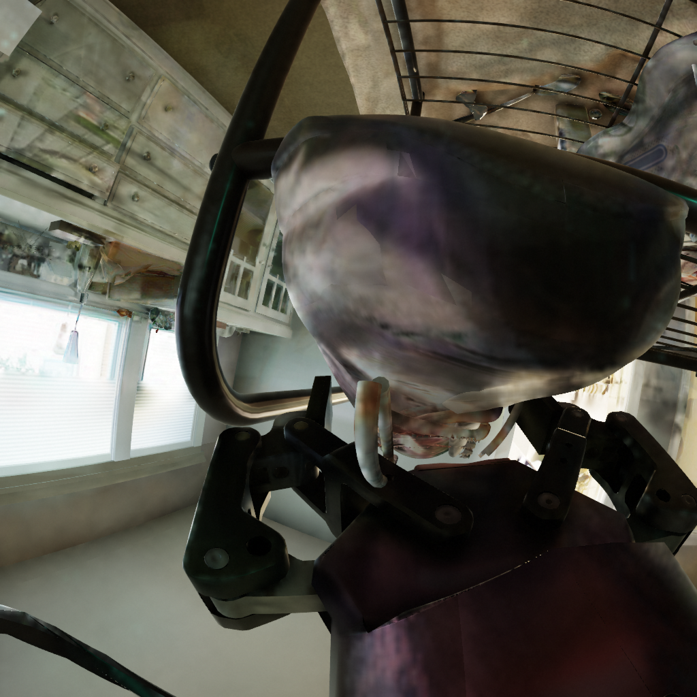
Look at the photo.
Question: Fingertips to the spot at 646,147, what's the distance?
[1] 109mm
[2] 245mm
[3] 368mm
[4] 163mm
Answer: [2]

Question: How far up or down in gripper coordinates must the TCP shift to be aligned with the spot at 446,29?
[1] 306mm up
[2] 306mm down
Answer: [1]

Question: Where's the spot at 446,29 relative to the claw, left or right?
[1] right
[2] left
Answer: [1]

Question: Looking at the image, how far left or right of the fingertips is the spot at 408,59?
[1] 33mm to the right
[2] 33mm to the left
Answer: [1]

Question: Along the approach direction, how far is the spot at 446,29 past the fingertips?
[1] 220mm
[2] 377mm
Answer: [1]

